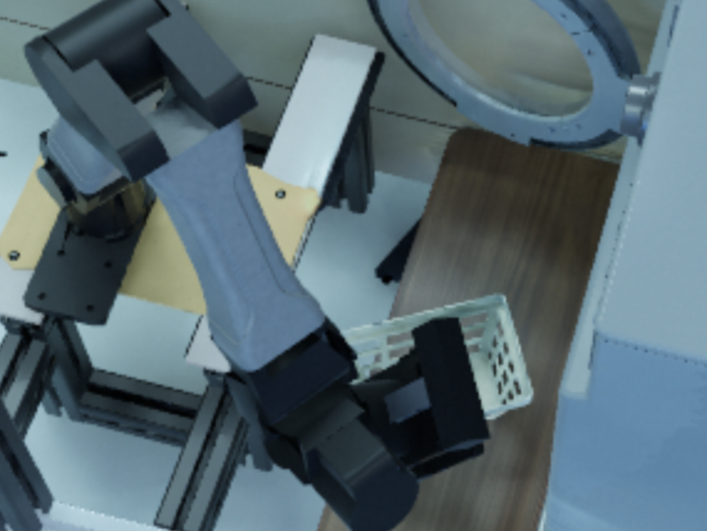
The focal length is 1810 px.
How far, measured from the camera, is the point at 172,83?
3.738 ft

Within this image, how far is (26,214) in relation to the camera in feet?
4.959

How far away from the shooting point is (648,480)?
118.3 cm

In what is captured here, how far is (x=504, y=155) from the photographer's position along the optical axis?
5.372ft

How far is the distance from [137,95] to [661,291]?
37.3cm

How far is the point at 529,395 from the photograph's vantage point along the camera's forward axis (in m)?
1.453

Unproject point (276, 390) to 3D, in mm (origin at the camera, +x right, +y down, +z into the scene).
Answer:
(-51, 83, 1234)

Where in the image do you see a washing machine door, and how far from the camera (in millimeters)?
(524, 68), 1444 millimeters

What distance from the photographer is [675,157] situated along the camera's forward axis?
106.7 centimetres

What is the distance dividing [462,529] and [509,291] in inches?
8.60

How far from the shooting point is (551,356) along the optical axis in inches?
60.70

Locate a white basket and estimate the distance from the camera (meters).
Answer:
(390, 328), 1.500 meters

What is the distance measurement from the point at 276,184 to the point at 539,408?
11.34 inches

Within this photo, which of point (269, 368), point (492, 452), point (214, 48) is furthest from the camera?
point (492, 452)

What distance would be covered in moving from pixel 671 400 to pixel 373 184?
744 mm

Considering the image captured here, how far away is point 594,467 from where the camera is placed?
1.192m

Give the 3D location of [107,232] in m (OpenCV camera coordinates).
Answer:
(-0.195, -0.028, 1.480)

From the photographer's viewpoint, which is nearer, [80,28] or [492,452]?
[80,28]

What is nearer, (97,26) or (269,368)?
(97,26)
